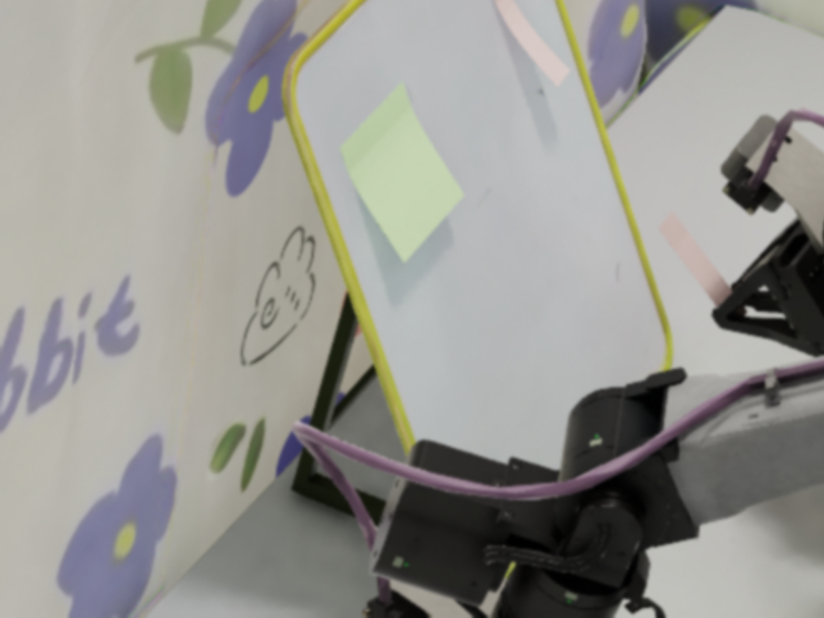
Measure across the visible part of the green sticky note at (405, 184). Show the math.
True size ≈ 7.5 cm
Edges: (369, 117), (432, 232)
Apparent size = sqrt((432 - 369)^2 + (232 - 117)^2) = 131 px
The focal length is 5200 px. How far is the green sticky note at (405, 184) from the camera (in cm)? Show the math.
Distance = focal length * true size / apparent size = 5200 * 7.5 / 131 = 297.7 cm
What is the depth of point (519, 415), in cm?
299.2
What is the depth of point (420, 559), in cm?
259.0
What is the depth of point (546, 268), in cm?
302.5
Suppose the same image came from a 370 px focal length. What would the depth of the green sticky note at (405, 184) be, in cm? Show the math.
Distance = focal length * true size / apparent size = 370 * 7.5 / 131 = 21.2 cm
